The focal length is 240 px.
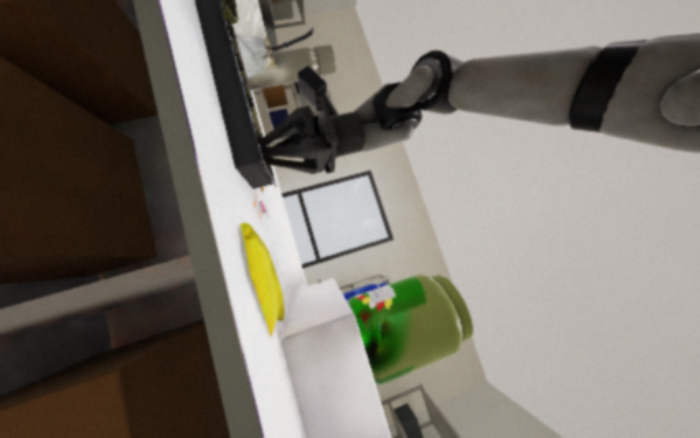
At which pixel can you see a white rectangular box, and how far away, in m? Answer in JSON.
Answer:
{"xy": [315, 363], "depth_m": 0.260}

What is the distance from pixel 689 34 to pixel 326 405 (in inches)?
16.17

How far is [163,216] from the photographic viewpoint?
727mm

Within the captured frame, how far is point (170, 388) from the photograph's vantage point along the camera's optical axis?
0.416 meters

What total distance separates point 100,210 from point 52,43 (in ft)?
1.091

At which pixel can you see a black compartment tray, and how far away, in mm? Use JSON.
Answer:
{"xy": [224, 56], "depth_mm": 314}

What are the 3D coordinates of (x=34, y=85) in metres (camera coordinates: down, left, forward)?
(-0.256, 0.605, 0.462)

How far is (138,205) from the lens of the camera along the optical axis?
65.3 cm

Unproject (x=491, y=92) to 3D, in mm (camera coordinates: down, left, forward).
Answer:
(-125, -140, 238)

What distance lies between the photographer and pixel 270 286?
0.242 meters

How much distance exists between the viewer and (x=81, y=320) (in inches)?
23.62

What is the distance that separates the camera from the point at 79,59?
0.517 meters

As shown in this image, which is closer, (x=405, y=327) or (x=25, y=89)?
(x=405, y=327)

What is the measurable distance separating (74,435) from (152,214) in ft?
1.826

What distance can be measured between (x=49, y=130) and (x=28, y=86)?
7.9 cm

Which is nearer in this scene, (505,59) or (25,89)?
(505,59)

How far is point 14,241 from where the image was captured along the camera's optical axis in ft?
1.185

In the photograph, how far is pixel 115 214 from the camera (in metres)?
0.566

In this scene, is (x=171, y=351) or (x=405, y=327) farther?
(x=171, y=351)
